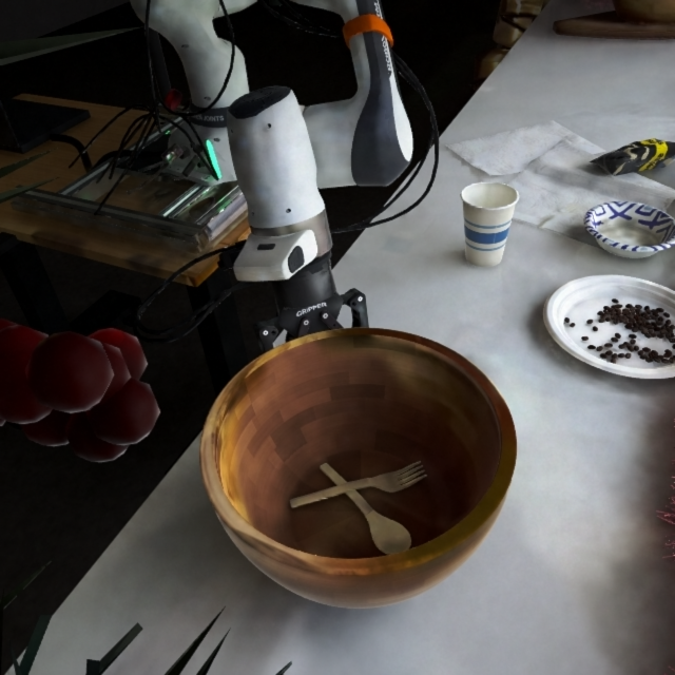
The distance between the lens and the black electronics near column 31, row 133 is 157.5 cm.
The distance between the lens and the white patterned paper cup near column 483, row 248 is 100.5 cm.
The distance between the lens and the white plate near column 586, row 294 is 94.6 cm.
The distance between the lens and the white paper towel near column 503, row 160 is 131.5 cm.
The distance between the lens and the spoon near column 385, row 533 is 65.8 cm.
